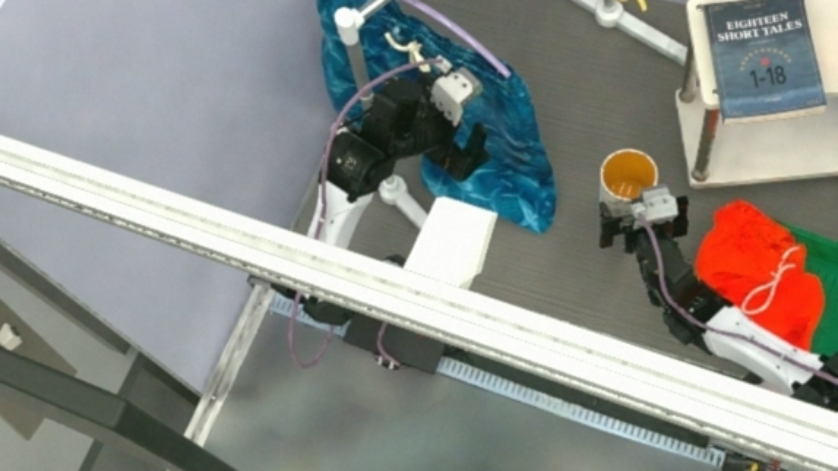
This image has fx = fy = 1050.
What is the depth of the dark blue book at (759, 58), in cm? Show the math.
True size ≈ 14.7 cm
Opposite edges: (714, 67), (814, 49)
Size in the image = √((814 − 714)² + (67 − 49)²) = 102 px
Depth = focal length × true size / size in the image = 1050 × 14.7 / 102 = 151.3 cm
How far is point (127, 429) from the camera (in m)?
0.779
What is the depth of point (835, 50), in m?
1.615
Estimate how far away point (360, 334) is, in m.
1.914
